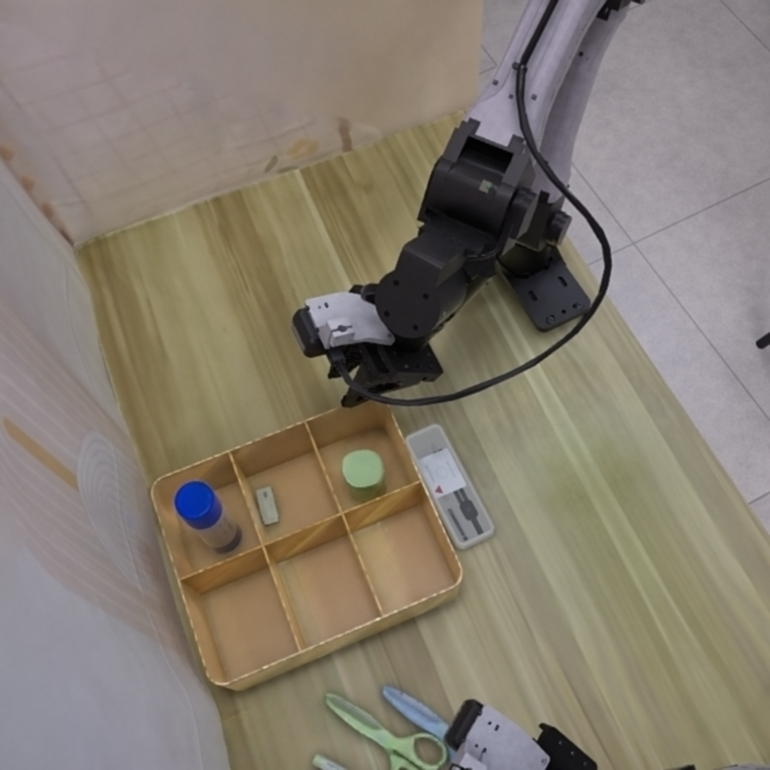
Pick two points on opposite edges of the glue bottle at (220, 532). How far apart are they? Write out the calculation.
Actual span: about 3.5 cm
Endpoints: (207, 544), (235, 521)
Span in the image = sqrt((235 - 207)^2 + (544 - 521)^2) = 36 px
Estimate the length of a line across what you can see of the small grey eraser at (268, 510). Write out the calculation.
Actual span: about 4.2 cm
Endpoints: (263, 487), (272, 525)
Span in the image = sqrt((272 - 263)^2 + (525 - 487)^2) = 39 px
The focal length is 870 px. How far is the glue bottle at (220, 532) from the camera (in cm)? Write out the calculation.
Depth = focal length * actual span / span in the image = 870 * 3.5 / 36 = 84.6 cm
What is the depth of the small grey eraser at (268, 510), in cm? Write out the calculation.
Depth = focal length * actual span / span in the image = 870 * 4.2 / 39 = 93.7 cm
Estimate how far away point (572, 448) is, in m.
0.94
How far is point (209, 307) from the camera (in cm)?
104.6
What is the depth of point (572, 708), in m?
0.83
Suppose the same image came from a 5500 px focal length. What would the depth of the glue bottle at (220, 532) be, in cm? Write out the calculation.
Depth = focal length * actual span / span in the image = 5500 * 3.5 / 36 = 534.7 cm
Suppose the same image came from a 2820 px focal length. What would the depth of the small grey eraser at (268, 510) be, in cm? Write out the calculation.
Depth = focal length * actual span / span in the image = 2820 * 4.2 / 39 = 303.7 cm
